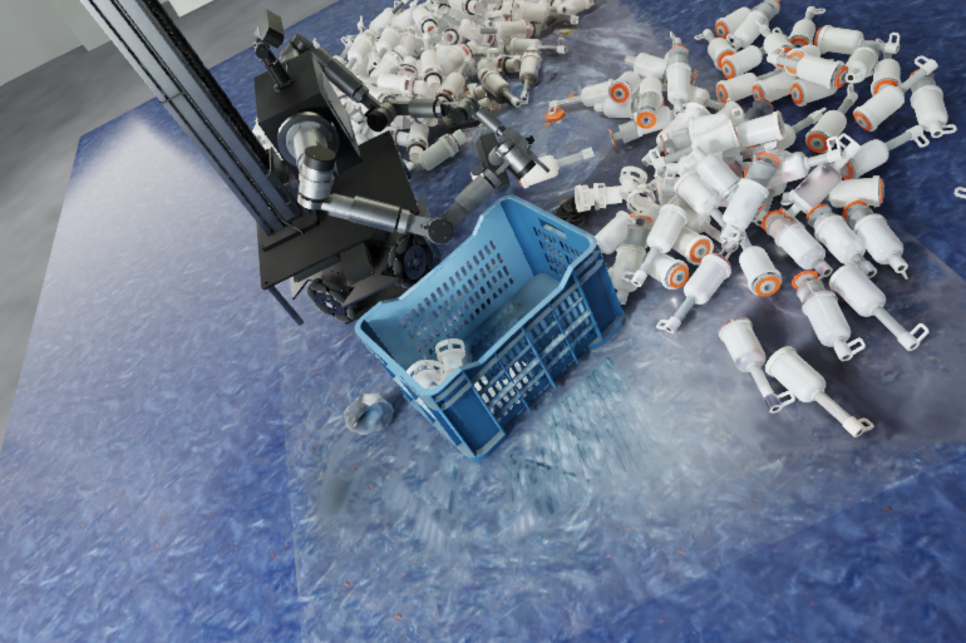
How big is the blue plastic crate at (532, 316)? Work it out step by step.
Physical size ≈ 62.4 cm
Opposite edges: (409, 402), (585, 231)
Size in pixels = √((585 − 409)² + (402 − 231)²) = 245 px
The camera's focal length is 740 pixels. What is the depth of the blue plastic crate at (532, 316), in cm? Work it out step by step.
Distance = focal length × physical size / size in pixels = 740 × 62.4 / 245 = 188.5 cm
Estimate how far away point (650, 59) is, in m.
2.546
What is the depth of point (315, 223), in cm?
220.8
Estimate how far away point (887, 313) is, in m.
1.711
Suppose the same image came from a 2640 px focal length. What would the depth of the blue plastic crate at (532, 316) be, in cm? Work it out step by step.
Distance = focal length × physical size / size in pixels = 2640 × 62.4 / 245 = 672.4 cm
